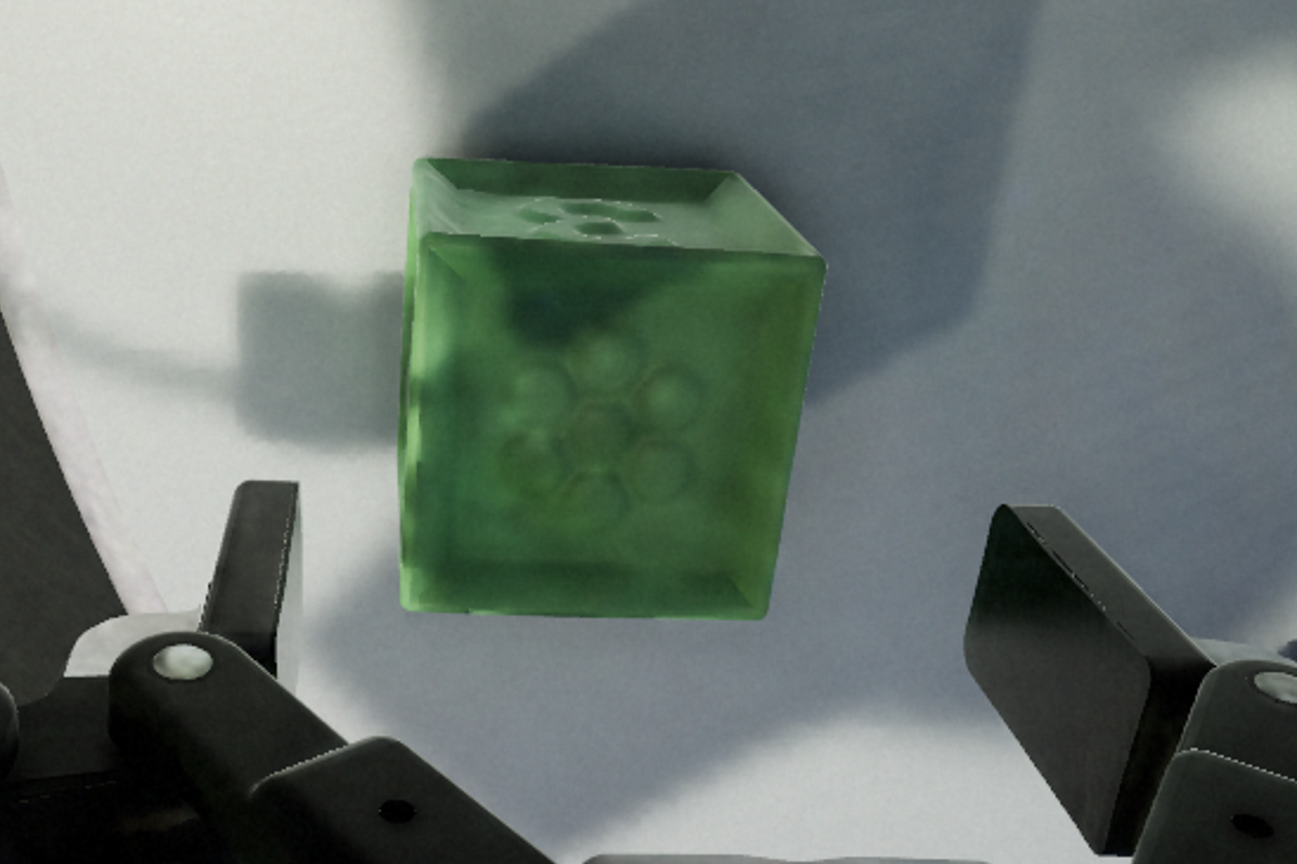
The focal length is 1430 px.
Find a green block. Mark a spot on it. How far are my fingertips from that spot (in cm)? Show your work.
Where the fingertips would meet: at (628, 531), depth ≈ 17.4 cm
Green block: at (599, 375), depth ≈ 19.4 cm
Forward = object depth - fingertip depth = 19.4 - 17.4 = 2.0 cm
Right of the fingertips ≈ -0.1 cm
Down from the fingertips ≈ -2.1 cm
Total distance = √(forward² + right² + down²) = √(2.0² + (-0.1)² + (-2.1)²) = 2.9 cm
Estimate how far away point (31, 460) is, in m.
1.400
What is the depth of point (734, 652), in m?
0.274
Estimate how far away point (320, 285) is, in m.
0.241
